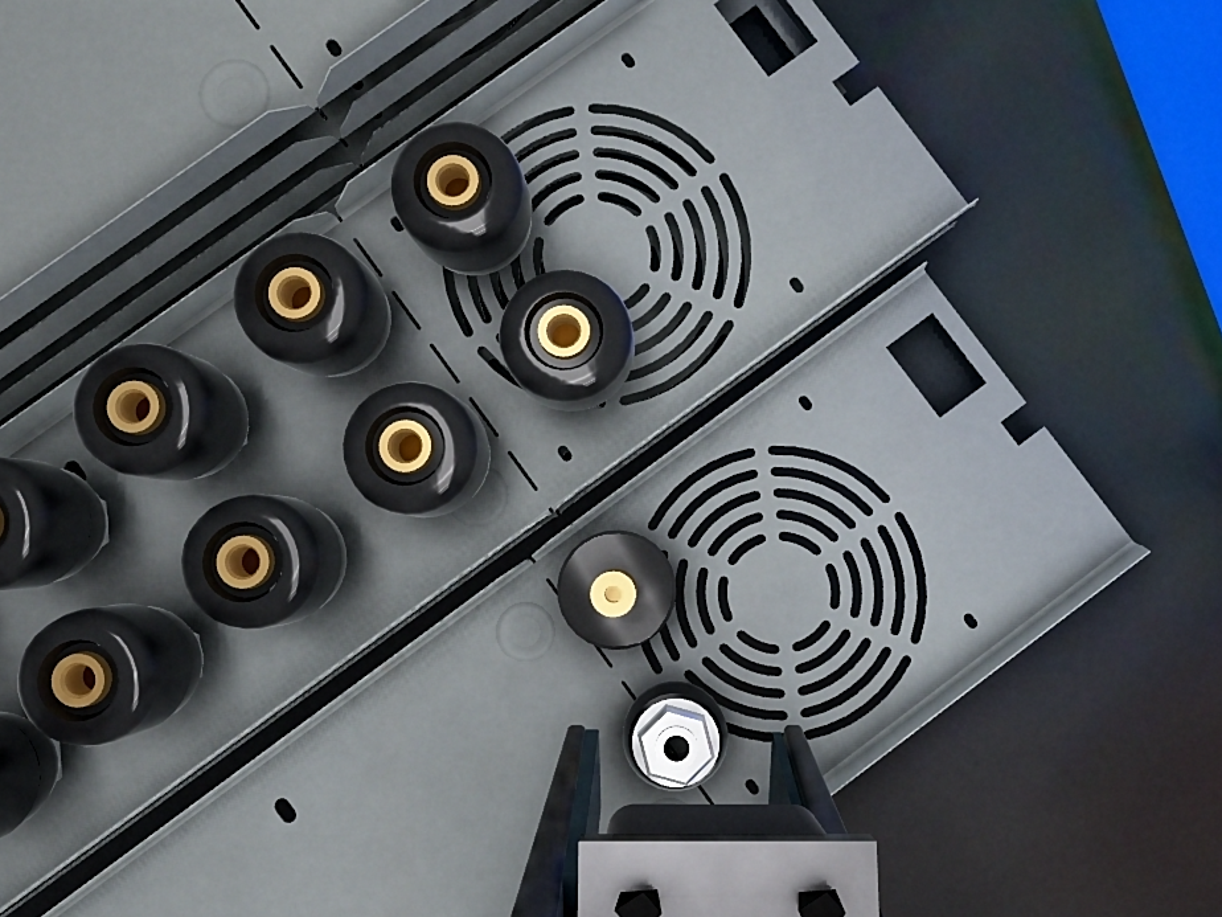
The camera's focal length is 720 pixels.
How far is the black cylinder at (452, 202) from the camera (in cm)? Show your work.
Physical size ≈ 3.0 cm
Endpoints: (404, 227), (520, 169)
Apparent size = sqrt((520 - 404)^2 + (227 - 169)^2) = 130 px
Distance from the camera = focal length * physical size / apparent size = 720 * 3.0 / 130 = 16.6 cm
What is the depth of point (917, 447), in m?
0.211
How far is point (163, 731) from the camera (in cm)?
19.4
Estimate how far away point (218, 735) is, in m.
0.194
